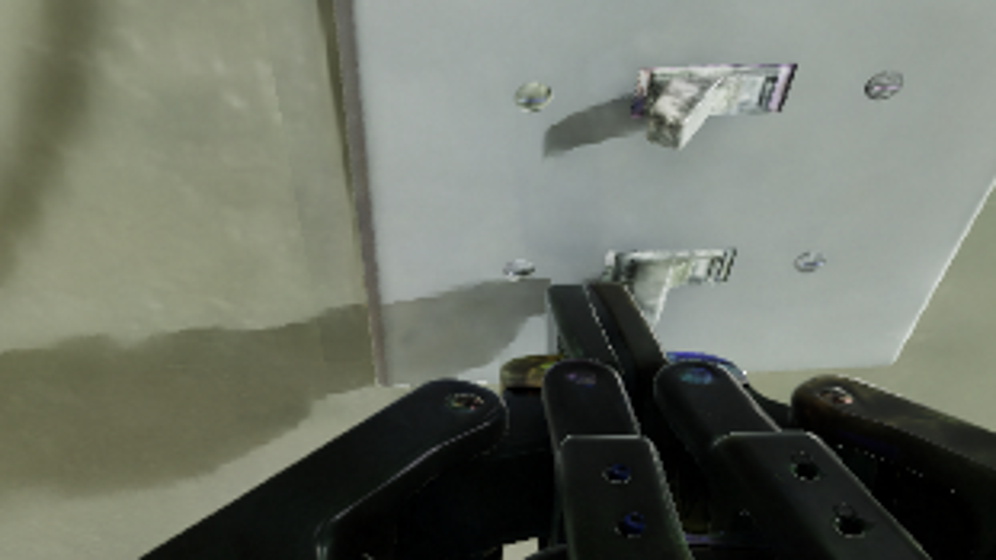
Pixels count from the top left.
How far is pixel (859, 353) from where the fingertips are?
That's about 7.5 cm.
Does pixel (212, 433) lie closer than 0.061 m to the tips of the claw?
no
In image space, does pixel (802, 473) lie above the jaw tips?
No.
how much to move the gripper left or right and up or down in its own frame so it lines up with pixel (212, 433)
You'd move 8.7 cm left and 4.6 cm down.
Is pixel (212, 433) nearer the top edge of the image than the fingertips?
No.
